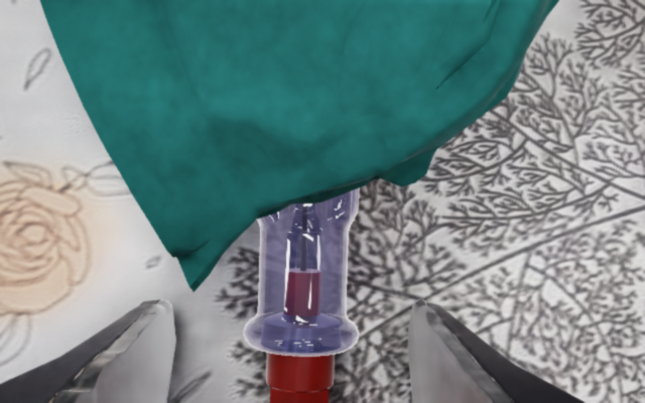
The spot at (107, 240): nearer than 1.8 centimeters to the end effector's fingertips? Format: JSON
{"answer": false}

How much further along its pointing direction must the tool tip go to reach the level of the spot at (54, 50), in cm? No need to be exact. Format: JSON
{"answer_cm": 4}

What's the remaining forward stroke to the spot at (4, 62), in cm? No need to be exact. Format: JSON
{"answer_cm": 4}

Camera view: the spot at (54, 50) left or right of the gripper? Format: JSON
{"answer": "left"}

